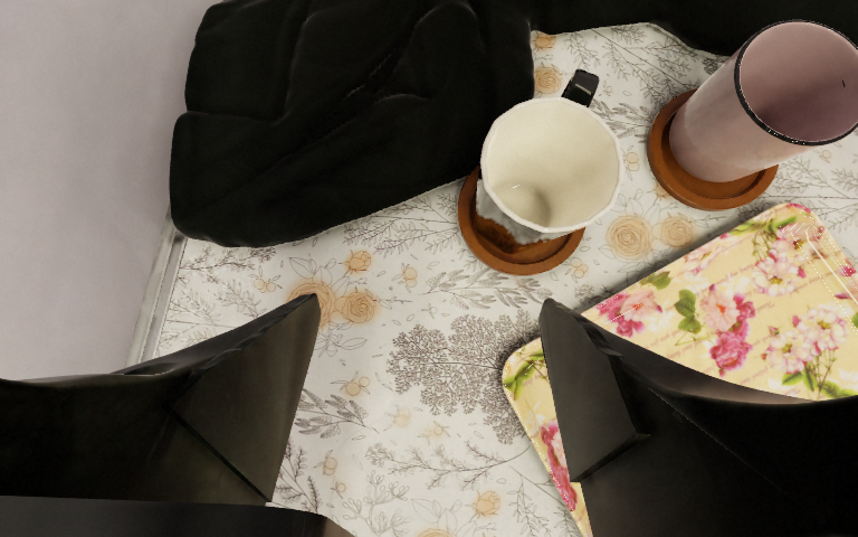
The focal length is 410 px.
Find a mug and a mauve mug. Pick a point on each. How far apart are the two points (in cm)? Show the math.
Mug: at (553, 143), depth ~ 28.2 cm
Mauve mug: at (759, 114), depth ~ 34.6 cm
Offset across the image ~ 20.0 cm
Depth offset = 34.6 - 28.2 = 6.4 cm
Straight-line distance = sqrt(offset across the image**2 + depth offset**2) = sqrt(20.0**2 + 6.4**2) = 21.0 cm
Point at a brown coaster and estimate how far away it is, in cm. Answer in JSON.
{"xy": [736, 192], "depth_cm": 35.0}
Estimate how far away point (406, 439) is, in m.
0.329
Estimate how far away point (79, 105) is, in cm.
29.5
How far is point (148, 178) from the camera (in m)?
0.373
